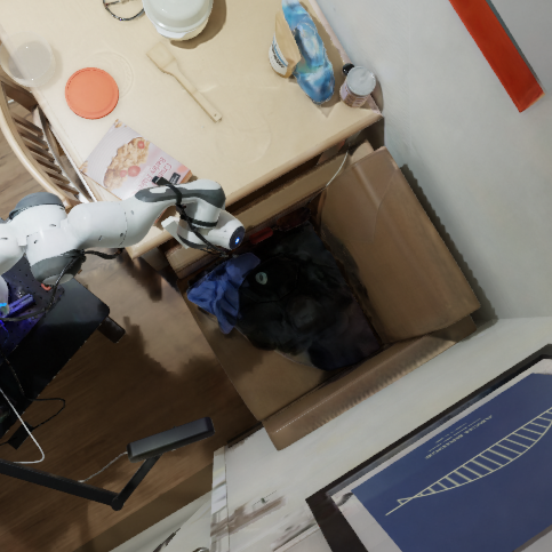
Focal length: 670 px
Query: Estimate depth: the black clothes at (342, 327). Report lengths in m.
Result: 2.34 metres
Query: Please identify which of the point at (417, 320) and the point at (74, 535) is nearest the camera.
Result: the point at (417, 320)
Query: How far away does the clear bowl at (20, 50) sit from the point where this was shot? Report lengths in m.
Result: 2.04 metres
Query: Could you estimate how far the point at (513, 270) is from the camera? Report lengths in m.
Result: 1.90 metres
